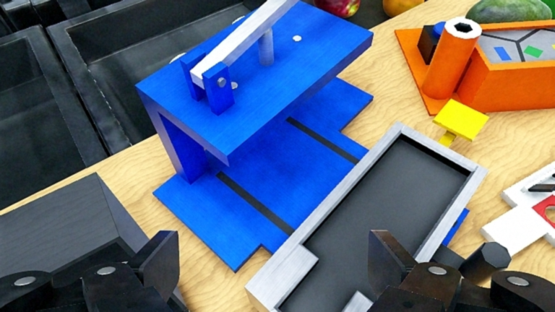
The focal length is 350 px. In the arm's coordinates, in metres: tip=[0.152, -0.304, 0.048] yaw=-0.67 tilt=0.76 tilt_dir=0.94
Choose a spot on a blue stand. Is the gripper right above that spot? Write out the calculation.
Blue stand: at (243, 117)
Spot straight below the gripper: (281, 308)
Offset right in the image ≈ -0.022 m
Offset up in the image ≈ 0.101 m
Image right, in the arm's axes = (cos(yaw), sin(yaw)) = (cos(-0.67), sin(-0.67)) = (0.784, -0.621)
Image up, in the arm's axes = (-sin(yaw), cos(yaw)) = (0.621, 0.784)
Move = offset right × image right + offset up × image up = -0.022 × (0.784, -0.621) + 0.101 × (0.621, 0.784) = (0.045, 0.093) m
Goal = tip + move = (0.152, -0.304) + (0.045, 0.093) = (0.197, -0.211) m
Distance to move = √(0.045² + 0.093²) = 0.103 m
Lined up (within 0.02 m)? 0.103 ≥ 0.02, so no
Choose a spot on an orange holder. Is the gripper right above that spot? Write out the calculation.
Orange holder: at (440, 61)
Spot straight below the gripper: (281, 308)
Offset right in the image ≈ 0.170 m
Offset up in the image ≈ 0.238 m
Image right, in the arm's axes = (cos(yaw), sin(yaw)) = (cos(-0.67), sin(-0.67)) = (0.784, -0.621)
Image up, in the arm's axes = (-sin(yaw), cos(yaw)) = (0.621, 0.784)
Move = offset right × image right + offset up × image up = 0.170 × (0.784, -0.621) + 0.238 × (0.621, 0.784) = (0.281, 0.081) m
Goal = tip + move = (0.152, -0.304) + (0.281, 0.081) = (0.433, -0.223) m
Distance to move = √(0.281² + 0.081²) = 0.292 m
Lined up (within 0.02 m)? 0.292 ≥ 0.02, so no
